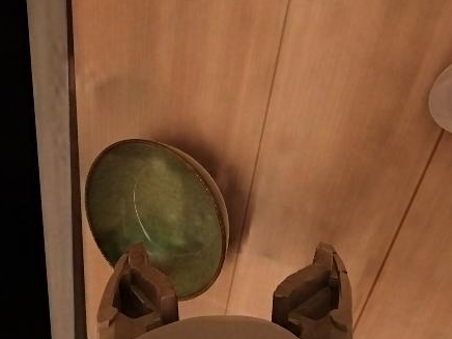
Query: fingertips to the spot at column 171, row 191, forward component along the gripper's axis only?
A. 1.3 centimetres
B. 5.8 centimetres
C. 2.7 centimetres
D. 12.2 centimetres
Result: D
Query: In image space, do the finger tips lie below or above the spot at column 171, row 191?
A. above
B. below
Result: B
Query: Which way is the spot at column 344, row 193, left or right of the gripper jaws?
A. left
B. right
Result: B
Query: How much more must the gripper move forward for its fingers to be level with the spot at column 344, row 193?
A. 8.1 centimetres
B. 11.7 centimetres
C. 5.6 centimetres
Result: C
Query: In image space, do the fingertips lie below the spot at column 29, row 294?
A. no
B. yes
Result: A
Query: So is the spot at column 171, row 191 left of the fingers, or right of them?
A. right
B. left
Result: B
